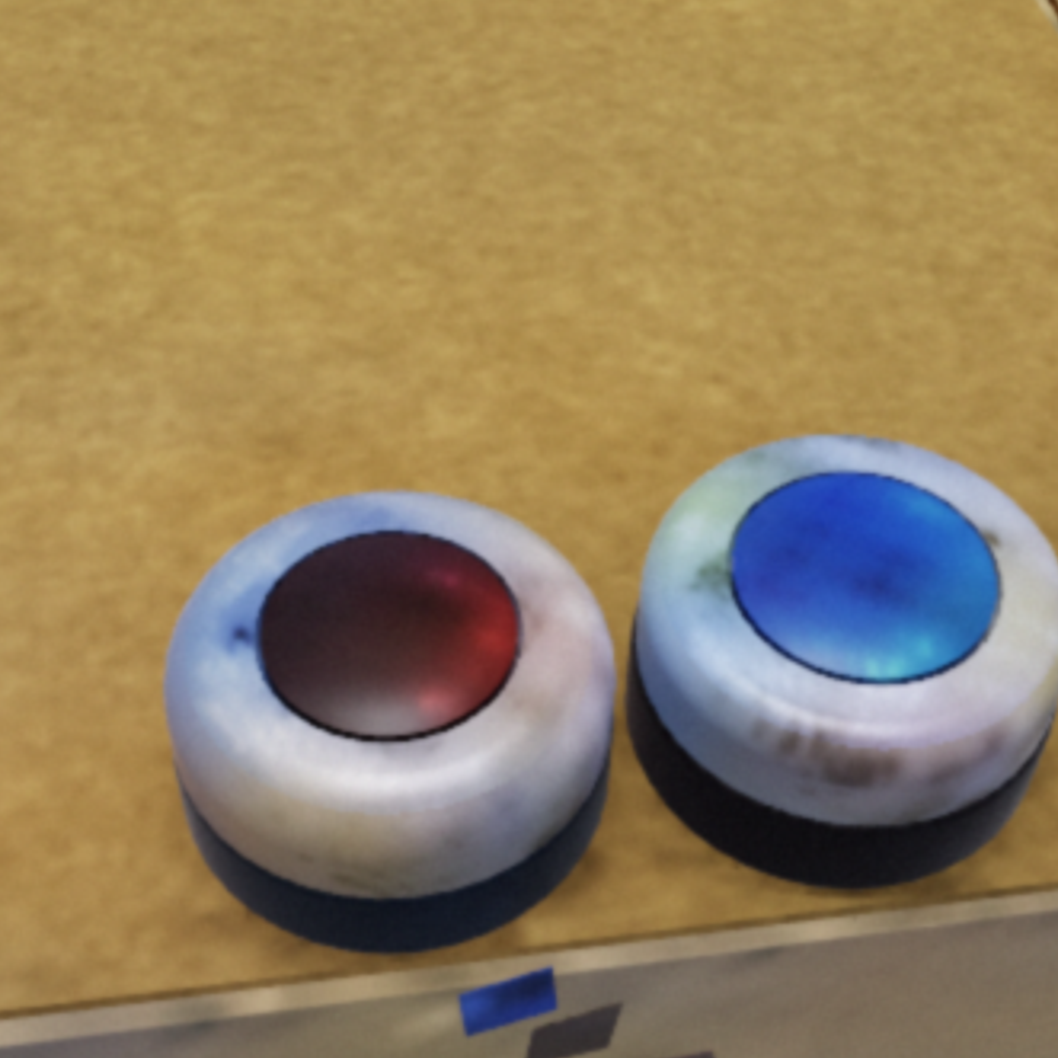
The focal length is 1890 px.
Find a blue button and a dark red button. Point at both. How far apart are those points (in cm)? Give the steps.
Blue button: pixel (890, 605), depth ≈ 29.5 cm
Dark red button: pixel (388, 618), depth ≈ 28.8 cm
Offset across the image ≈ 7.7 cm
Depth offset = 29.5 − 28.8 = 0.7 cm
Total distance = √(offset across the image² + depth offset²) = √(7.7² + 0.7²) = 7.7 cm
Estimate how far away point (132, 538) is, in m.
0.35
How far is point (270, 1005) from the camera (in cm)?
29.4
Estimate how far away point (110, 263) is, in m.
0.40
